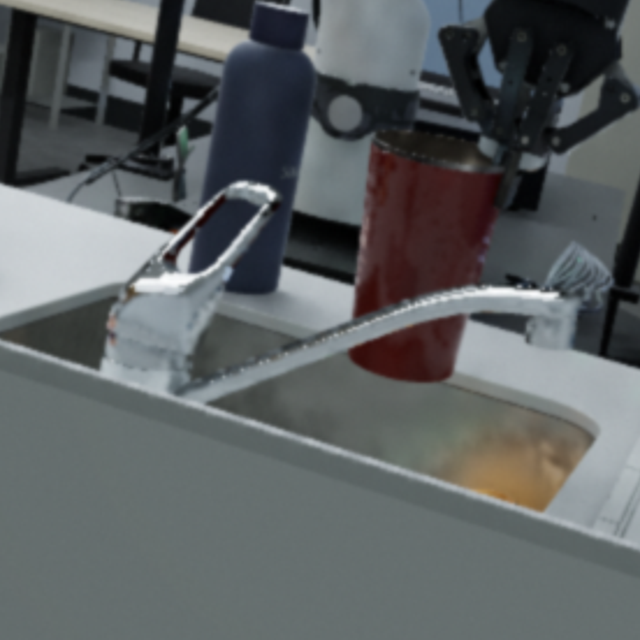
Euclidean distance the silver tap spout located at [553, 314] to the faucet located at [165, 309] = 7.6 inches
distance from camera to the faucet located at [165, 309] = 26.7 inches
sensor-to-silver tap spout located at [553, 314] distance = 23.8 inches
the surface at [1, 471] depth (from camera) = 20.8 inches
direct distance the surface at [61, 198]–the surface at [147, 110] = 9.7 inches
